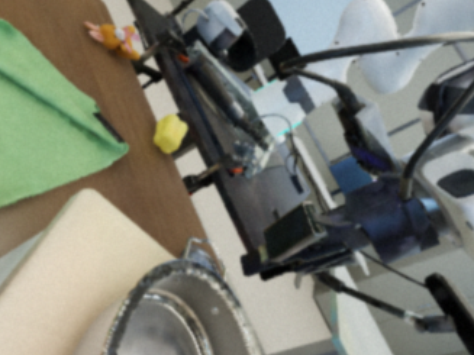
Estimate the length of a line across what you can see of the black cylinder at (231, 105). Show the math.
Real size: about 26.1 cm
Opposite edges: (191, 59), (268, 147)
Size in the image = sqrt((268 - 191)^2 + (147 - 59)^2) = 117 px
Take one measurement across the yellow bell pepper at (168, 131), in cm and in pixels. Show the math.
Real size: about 6.0 cm
Opposite edges: (160, 149), (177, 116)
Size in the image = sqrt((177 - 160)^2 + (149 - 116)^2) = 37 px
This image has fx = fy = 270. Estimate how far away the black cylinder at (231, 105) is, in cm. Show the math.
Depth = focal length * real size / size in the image = 270 * 26.1 / 117 = 60.2 cm
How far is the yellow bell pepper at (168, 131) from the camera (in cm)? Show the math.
Depth = focal length * real size / size in the image = 270 * 6.0 / 37 = 43.8 cm
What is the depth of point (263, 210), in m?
0.606
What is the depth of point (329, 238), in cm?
24.2
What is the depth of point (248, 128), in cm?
61.6
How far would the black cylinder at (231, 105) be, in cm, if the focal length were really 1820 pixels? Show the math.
Depth = focal length * real size / size in the image = 1820 * 26.1 / 117 = 406.0 cm
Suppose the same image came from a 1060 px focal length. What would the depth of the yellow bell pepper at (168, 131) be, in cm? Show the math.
Depth = focal length * real size / size in the image = 1060 * 6.0 / 37 = 171.9 cm
